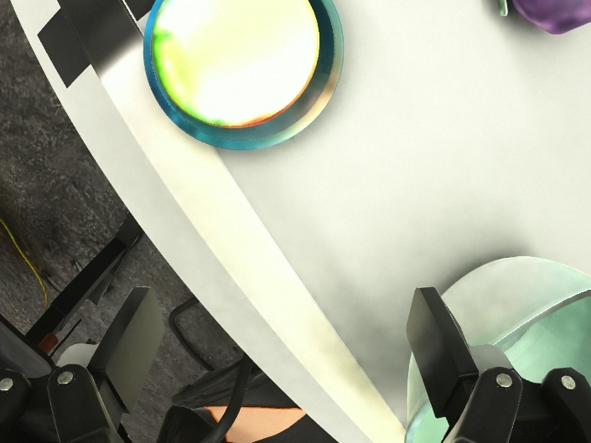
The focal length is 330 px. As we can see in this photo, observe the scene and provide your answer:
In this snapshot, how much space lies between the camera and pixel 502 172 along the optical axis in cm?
16.9

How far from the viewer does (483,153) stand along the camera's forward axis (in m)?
0.17

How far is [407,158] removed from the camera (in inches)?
6.61

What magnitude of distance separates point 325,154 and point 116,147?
117mm

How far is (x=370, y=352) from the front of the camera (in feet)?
0.73

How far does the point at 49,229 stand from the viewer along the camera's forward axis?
41.99 inches

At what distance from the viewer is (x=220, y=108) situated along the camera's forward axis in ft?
0.42

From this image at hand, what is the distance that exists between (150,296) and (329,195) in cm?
10.9

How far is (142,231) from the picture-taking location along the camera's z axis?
3.482ft

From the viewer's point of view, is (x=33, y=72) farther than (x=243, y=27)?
Yes

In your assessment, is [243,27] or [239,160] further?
[239,160]

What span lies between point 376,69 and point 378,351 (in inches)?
7.27

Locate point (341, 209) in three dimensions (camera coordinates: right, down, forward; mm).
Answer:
(25, -6, 180)

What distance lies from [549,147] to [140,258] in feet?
3.93

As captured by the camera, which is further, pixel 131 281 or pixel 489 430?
pixel 131 281

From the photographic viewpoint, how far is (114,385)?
2.71 inches

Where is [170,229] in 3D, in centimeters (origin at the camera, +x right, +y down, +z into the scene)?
(-7.4, 0.5, 18.6)
